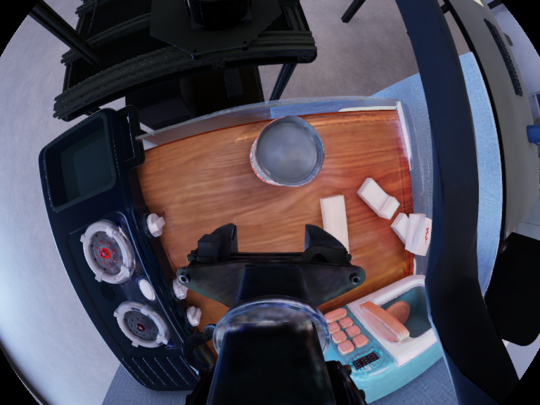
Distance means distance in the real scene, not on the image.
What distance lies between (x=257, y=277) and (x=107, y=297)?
279mm

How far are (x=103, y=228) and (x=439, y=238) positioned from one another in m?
0.291

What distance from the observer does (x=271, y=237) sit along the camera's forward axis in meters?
0.282

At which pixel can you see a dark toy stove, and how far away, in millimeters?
[135,289], 223 millimeters

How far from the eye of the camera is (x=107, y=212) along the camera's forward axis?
20.7cm

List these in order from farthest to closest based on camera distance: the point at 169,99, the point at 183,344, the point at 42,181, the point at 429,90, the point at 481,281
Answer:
the point at 169,99 → the point at 481,281 → the point at 42,181 → the point at 183,344 → the point at 429,90

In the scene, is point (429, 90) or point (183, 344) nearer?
point (429, 90)

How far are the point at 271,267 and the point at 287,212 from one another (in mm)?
184

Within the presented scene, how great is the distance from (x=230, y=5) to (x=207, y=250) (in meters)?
0.272

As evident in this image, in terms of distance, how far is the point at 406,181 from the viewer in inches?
12.03

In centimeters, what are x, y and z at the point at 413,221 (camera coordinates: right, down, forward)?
(23.0, 3.0, 28.3)

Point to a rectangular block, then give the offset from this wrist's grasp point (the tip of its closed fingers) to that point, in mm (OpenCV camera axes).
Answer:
(423, 225), offset (241, 6, 104)

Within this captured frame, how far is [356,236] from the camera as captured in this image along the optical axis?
0.301 m

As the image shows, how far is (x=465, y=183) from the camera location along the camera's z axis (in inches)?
0.74

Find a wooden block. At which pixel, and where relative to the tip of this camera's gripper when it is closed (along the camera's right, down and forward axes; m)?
[370, 196], offset (0.144, -0.039, 0.116)

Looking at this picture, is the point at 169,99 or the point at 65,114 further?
the point at 169,99

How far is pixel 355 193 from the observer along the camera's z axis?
0.293m

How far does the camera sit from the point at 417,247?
0.272 m

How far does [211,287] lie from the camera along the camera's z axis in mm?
104

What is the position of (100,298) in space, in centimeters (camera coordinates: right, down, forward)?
(-24.8, 14.0, 21.6)
